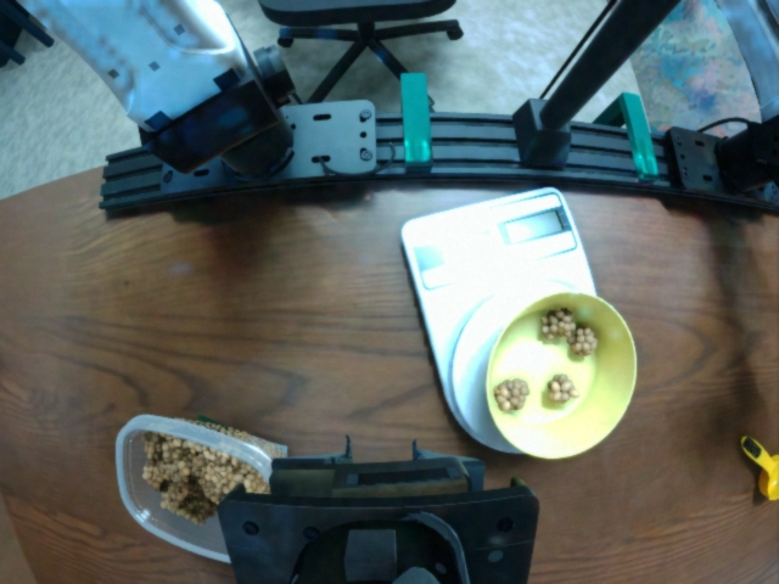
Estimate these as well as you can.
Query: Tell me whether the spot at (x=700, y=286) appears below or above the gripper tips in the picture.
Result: Above
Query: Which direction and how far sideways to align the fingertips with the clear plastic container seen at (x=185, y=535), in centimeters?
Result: 17.7 cm to the left
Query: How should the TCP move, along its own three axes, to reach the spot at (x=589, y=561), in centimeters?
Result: 22.9 cm to the right, 20.8 cm down, 10.7 cm forward
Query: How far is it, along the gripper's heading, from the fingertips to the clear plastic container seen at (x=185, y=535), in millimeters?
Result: Approximately 52 mm
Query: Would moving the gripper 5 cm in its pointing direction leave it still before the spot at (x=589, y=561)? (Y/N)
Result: Y
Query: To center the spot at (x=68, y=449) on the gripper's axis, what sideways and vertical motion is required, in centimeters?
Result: 39.8 cm to the left, 10.2 cm down
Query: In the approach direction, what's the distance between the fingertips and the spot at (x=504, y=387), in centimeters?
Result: Approximately 6.0 cm
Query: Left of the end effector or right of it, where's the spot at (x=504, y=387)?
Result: Right
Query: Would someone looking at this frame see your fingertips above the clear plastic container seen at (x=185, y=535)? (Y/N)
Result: Y
